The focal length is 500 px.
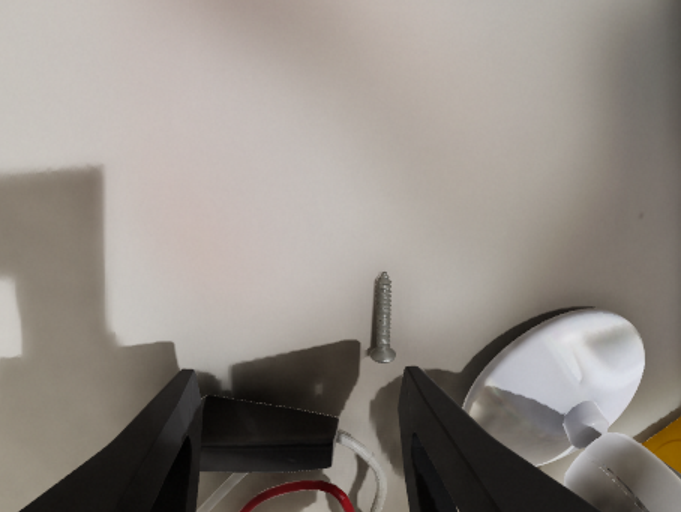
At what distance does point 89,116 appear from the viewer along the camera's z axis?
97 millimetres

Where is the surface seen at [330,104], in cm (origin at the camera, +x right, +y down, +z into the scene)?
(-0.2, -3.2, 10.2)

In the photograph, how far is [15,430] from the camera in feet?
0.46

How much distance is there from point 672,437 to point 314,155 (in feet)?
0.57

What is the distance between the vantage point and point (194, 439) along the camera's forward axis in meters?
0.10

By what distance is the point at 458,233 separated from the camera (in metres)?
0.12

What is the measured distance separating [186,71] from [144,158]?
21 mm

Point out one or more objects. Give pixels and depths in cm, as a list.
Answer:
- screw [383,329]: 12.5 cm

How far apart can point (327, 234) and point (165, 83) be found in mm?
49

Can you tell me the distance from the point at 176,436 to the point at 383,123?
75 mm

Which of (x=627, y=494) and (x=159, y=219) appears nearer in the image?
(x=627, y=494)

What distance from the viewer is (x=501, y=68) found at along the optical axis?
0.330 feet

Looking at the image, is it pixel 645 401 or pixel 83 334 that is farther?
pixel 645 401

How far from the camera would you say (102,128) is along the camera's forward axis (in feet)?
0.32

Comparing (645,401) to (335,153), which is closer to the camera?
(335,153)

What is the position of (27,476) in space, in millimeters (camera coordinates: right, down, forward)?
(-118, 82, 152)

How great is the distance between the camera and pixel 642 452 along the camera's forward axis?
78 mm

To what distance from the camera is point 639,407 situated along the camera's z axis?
0.16m
